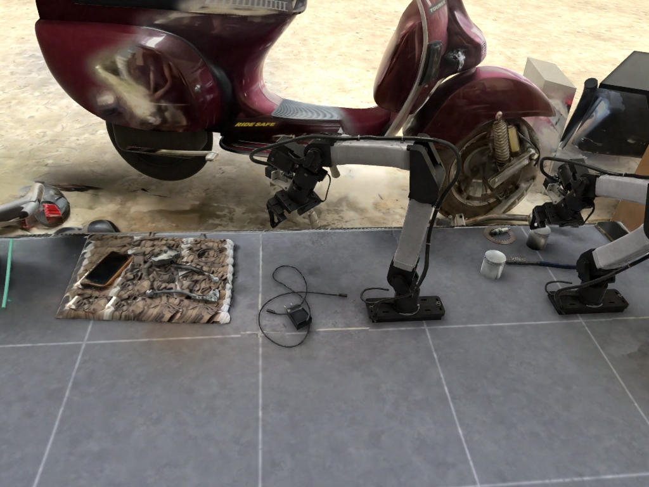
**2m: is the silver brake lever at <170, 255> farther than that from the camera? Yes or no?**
no

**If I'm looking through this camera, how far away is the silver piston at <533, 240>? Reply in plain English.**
The distance from the camera to the silver piston at <533, 240> comes out to 1.61m.

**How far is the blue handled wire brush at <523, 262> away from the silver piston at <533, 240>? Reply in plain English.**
The segment joining the blue handled wire brush at <523, 262> and the silver piston at <533, 240> has a length of 0.10m.

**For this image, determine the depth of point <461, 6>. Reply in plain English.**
As far as I can tell, point <461, 6> is 1.58m from the camera.

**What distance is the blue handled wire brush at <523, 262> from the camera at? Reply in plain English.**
The distance between the lens and the blue handled wire brush at <523, 262> is 1.55m.

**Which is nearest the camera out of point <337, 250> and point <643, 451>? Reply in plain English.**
Of point <337, 250> and point <643, 451>, the lower depth value goes to point <643, 451>.

